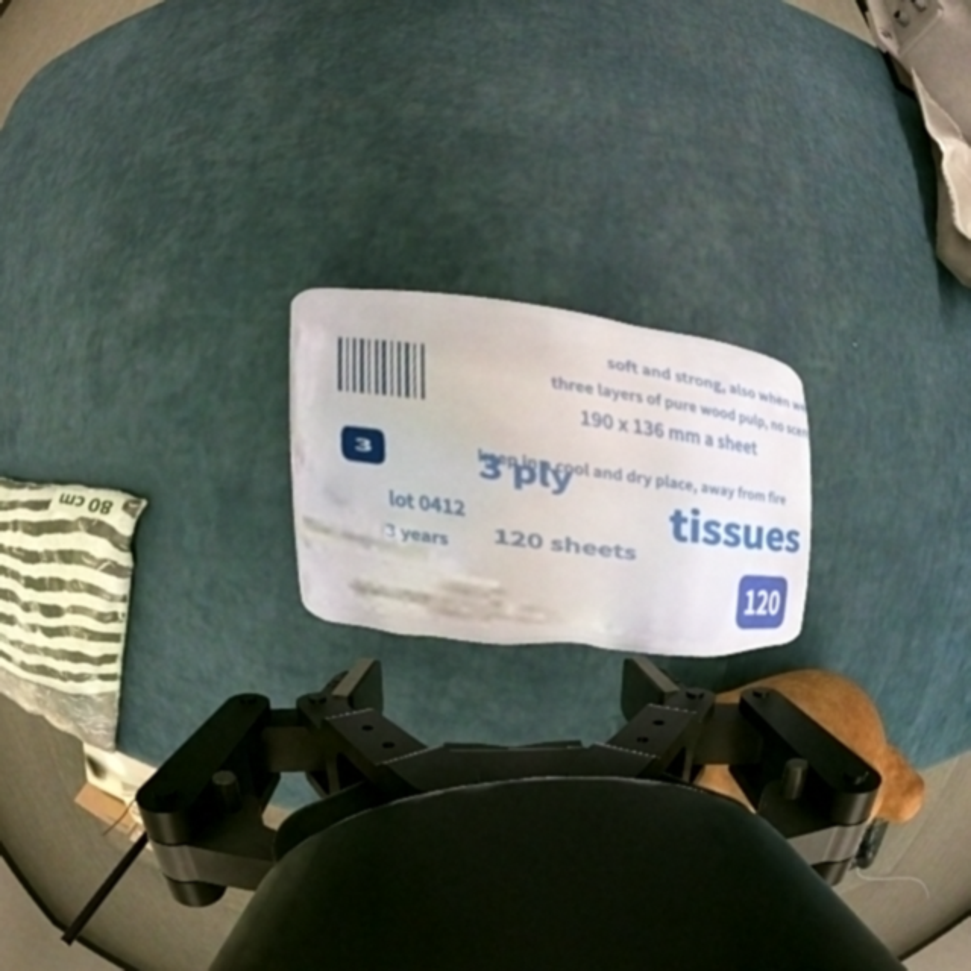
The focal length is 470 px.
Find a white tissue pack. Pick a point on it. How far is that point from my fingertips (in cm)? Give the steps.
Where the fingertips would meet: at (502, 682), depth ≈ 16.0 cm
White tissue pack: at (659, 436), depth ≈ 15.6 cm
Forward = object depth − fingertip depth = 15.6 − 16.0 = -0.4 cm
Right of the fingertips ≈ 5.4 cm
Down from the fingertips ≈ -8.8 cm
Distance = √(forward² + right² + down²) = √((-0.4)² + 5.4² + (-8.8)²) = 10.3 cm
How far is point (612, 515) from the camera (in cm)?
15.8
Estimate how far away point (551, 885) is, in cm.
2.4
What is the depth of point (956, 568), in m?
0.245
